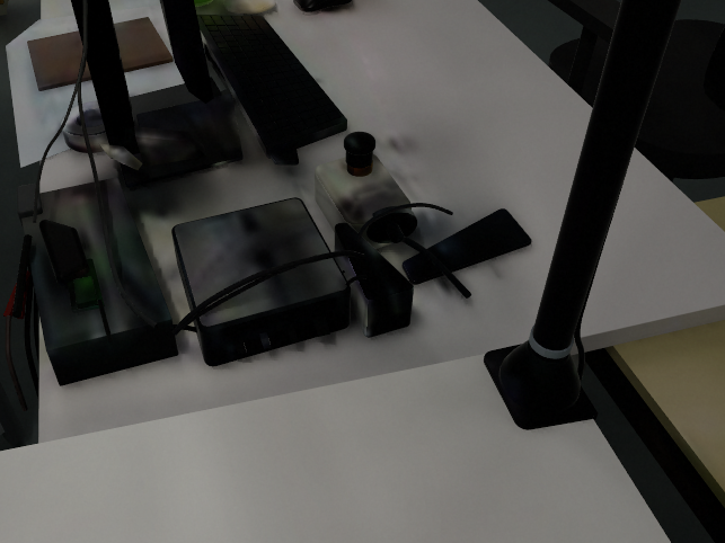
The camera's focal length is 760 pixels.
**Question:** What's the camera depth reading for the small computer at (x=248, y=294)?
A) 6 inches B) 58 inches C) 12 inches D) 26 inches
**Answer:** D

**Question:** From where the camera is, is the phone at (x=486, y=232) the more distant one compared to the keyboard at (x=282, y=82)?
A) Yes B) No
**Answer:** B

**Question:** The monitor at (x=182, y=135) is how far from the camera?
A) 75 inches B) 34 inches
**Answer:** B

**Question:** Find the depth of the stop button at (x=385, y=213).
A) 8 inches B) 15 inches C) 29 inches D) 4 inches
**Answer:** C

